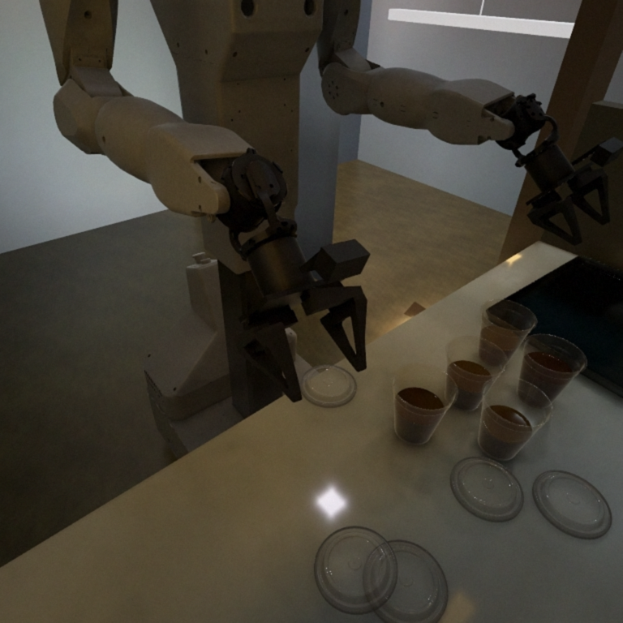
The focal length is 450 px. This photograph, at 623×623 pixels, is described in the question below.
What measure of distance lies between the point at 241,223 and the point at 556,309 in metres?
0.75

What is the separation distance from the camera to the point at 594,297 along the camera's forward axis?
979mm

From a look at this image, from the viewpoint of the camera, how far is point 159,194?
542 millimetres

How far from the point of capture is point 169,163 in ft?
1.63

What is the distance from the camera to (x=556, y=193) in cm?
75.1

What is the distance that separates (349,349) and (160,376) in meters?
1.00

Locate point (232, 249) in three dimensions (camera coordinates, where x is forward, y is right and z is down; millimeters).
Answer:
(962, -171, -134)

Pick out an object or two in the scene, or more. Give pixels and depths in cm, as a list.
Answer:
- clear plastic lid (350,595): 47.1 cm

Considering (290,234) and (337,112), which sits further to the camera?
(337,112)

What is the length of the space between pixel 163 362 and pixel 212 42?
921mm

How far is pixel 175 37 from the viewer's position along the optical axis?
0.81 metres

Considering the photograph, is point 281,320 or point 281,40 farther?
point 281,40

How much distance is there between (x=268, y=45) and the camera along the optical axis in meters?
0.74

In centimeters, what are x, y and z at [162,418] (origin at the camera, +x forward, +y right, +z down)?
(140.5, -46.9, 33.8)

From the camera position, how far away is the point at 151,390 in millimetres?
1417

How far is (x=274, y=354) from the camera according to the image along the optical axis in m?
0.41

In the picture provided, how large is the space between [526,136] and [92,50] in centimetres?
70.9

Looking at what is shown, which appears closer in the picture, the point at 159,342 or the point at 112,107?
the point at 112,107
